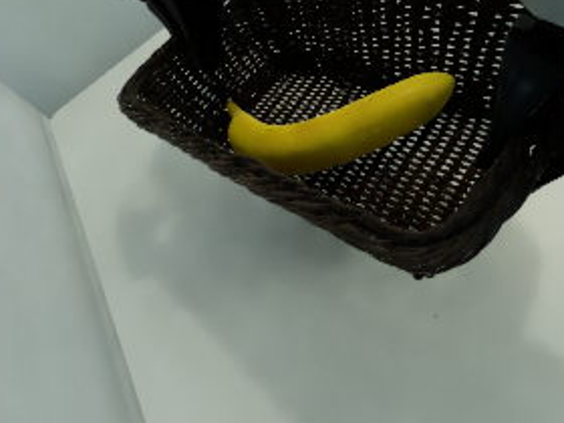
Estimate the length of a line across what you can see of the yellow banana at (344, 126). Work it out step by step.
Physical size ~ 15.8 cm
Edges: (229, 143), (436, 113)
Size in pixels = sqrt((436 - 229)**2 + (143 - 113)**2) = 209 px
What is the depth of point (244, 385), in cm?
30.3
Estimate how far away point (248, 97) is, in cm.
38.4
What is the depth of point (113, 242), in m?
0.452
